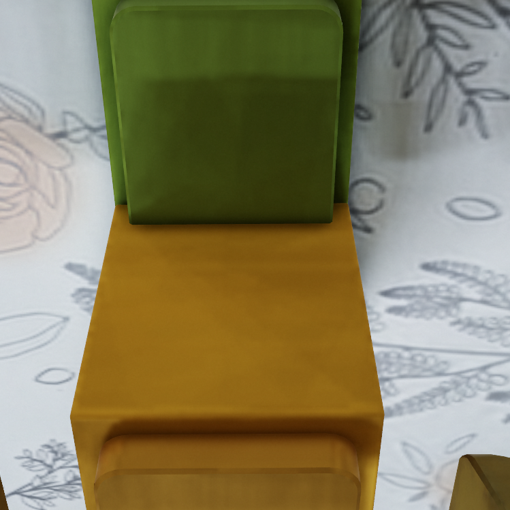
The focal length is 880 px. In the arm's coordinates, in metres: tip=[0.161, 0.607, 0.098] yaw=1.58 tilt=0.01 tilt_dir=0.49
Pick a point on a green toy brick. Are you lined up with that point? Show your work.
Green toy brick: pixel (233, 105)
Going straight down, the gripper lands at: (233, 330)
Gap right in the picture ≈ 0.000 m
Gap up in the picture ≈ 0.035 m
Picture right, in the arm's axes = (cos(yaw), sin(yaw)) = (cos(1.58), sin(1.58)) = (-0.009, 1.000)
Picture up, in the arm's axes = (-sin(yaw), cos(yaw)) = (-1.000, -0.009)
Move = gap right * picture right + gap up * picture up = 0.000 * (-0.009, 1.000) + 0.035 * (-1.000, -0.009) = (-0.035, 0.000) m
New position = tip + move = (0.161, 0.607) + (-0.035, 0.000) = (0.126, 0.607) m
Length of the move = sqrt((-0.035)^2 + 0.000^2) = 0.035 m
Lined up (within 0.02 m)? 0.035 >= 0.02, so no
